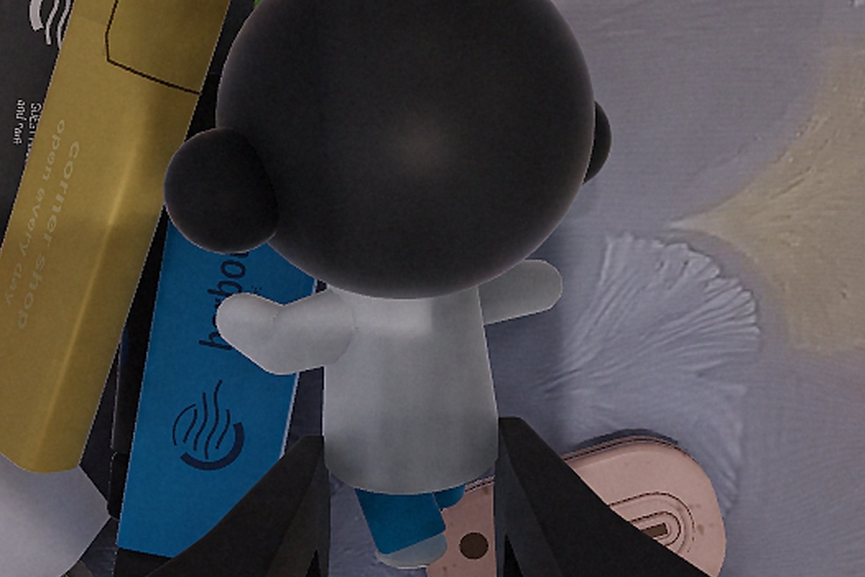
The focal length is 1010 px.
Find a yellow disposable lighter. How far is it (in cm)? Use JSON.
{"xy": [135, 66], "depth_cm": 14.2}
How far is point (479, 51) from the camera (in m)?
0.09
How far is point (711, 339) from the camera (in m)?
0.18
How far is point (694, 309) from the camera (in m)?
0.18
